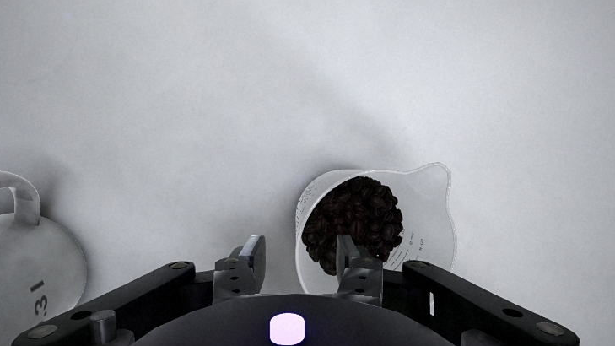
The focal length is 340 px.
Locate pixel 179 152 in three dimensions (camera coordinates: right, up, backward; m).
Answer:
(-0.089, 0.014, -0.236)

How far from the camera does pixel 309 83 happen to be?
0.24 metres

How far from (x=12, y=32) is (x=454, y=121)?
30.6 cm

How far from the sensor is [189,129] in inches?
9.26

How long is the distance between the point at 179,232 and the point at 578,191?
0.31 m

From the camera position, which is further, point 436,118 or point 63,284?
point 436,118

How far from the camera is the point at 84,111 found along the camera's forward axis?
0.740 ft

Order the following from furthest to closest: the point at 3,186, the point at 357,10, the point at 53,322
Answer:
the point at 357,10
the point at 3,186
the point at 53,322

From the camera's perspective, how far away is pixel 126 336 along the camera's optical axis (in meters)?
0.09

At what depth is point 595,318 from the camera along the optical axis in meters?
0.29

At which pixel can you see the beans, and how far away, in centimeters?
(385, 191), 21.5 centimeters

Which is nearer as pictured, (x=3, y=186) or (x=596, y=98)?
(x=3, y=186)

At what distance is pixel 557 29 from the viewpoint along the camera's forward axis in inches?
10.34

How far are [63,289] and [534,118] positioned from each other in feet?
1.15

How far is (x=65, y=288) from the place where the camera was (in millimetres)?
208

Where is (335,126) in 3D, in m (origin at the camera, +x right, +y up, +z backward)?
(0.020, 0.034, -0.248)

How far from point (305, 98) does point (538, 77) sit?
18.2 cm

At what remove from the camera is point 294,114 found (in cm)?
24.3
